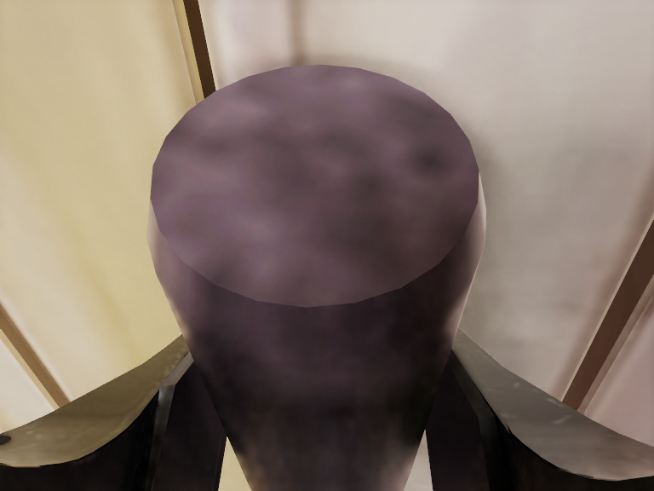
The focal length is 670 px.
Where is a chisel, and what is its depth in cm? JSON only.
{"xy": [341, 335], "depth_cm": 7.4}
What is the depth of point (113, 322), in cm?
18.2
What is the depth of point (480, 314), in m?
0.145
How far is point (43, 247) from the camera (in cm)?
16.0
